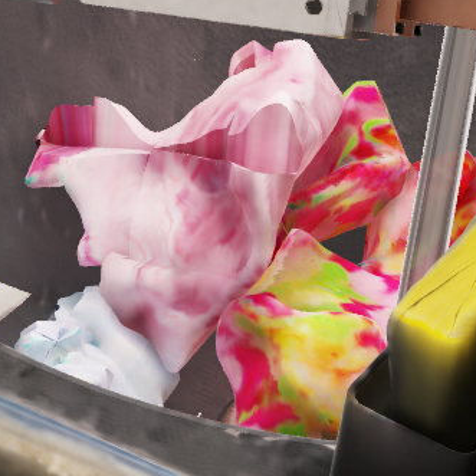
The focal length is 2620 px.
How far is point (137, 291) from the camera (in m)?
1.118
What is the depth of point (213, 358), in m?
1.181
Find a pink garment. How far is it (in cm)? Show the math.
Location: (179, 249)
Edges: (90, 266), (310, 46)
Apparent span = √((310 − 90)² + (266 − 46)²) = 311 px
Real span ≈ 13.5 cm
Depth = focal length × real span / apparent span = 2620 × 13.5 / 311 = 113.7 cm
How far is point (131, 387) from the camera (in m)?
1.106
